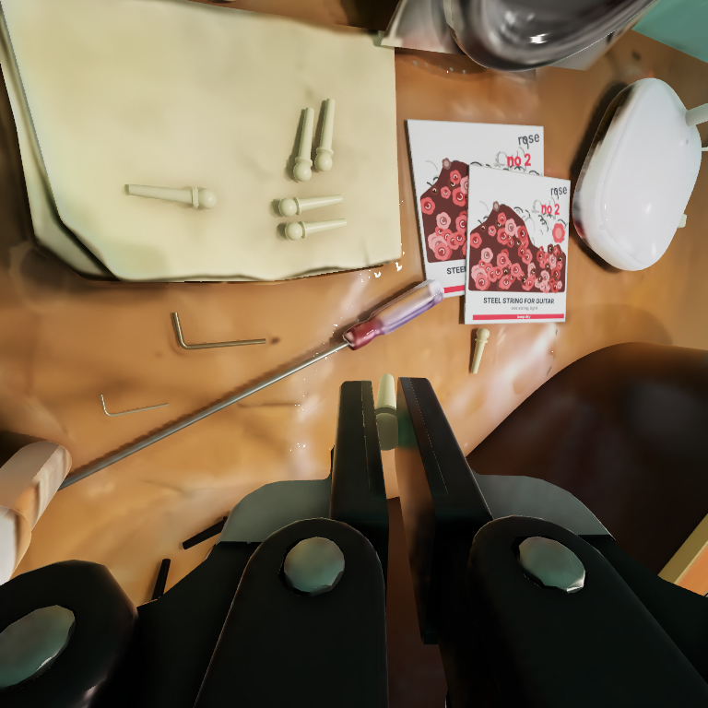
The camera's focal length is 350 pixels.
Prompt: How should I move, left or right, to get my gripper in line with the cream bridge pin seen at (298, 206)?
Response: left

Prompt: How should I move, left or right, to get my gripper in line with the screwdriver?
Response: right

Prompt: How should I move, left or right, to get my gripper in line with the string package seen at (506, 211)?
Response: right

